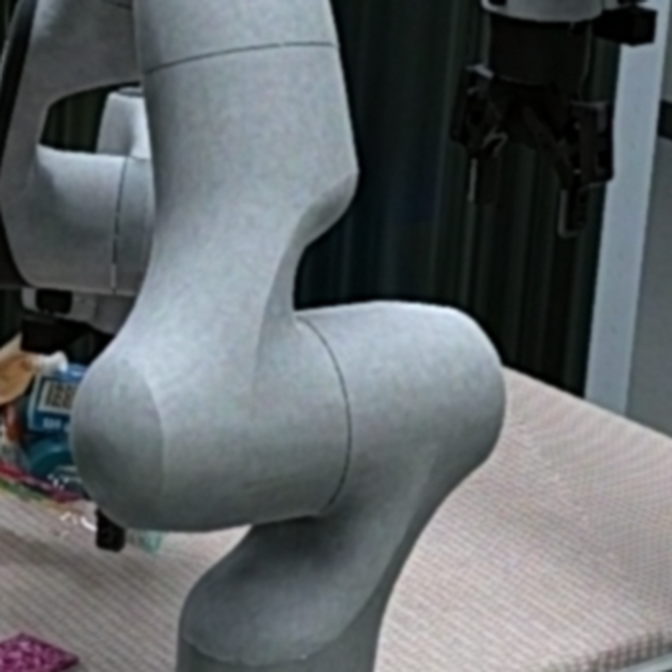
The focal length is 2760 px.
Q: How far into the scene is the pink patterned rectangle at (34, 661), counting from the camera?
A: around 1.96 m
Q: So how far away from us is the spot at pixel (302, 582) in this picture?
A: around 1.51 m
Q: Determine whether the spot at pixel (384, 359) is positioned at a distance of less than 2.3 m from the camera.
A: yes
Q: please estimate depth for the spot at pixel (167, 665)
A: around 1.98 m
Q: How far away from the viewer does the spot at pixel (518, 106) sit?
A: around 2.04 m
